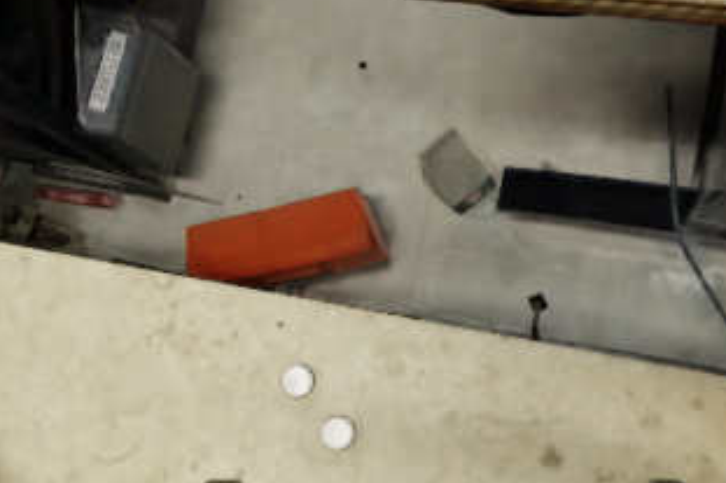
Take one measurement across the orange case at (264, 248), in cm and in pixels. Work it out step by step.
True span ≈ 31.1 cm
Edge pixels: (186, 267), (375, 223)
Apparent span = √((375 - 186)² + (267 - 223)²) = 194 px
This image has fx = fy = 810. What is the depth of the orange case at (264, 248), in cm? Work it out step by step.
Depth = focal length × true span / apparent span = 810 × 31.1 / 194 = 129.9 cm
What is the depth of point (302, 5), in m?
1.41
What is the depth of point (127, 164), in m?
1.24
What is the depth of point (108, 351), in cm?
38.2
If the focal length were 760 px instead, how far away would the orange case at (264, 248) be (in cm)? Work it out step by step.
Depth = focal length × true span / apparent span = 760 × 31.1 / 194 = 121.8 cm
